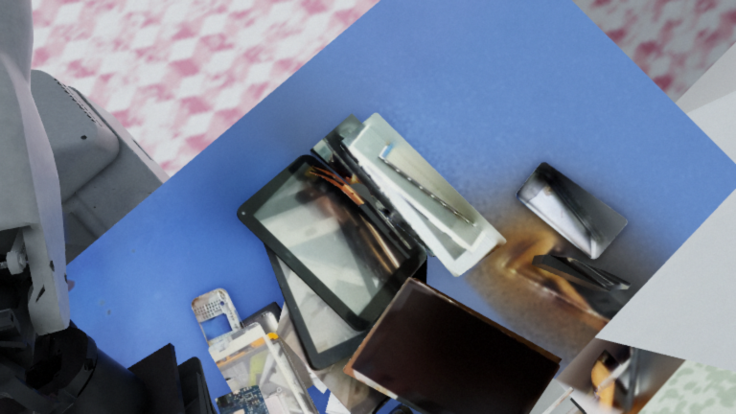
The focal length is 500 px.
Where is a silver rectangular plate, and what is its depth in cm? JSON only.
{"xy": [577, 218], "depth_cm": 61.8}
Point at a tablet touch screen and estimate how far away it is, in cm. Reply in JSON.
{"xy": [305, 230], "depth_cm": 56.8}
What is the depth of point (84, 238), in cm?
106.3
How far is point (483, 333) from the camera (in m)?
0.502
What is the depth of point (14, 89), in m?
0.302
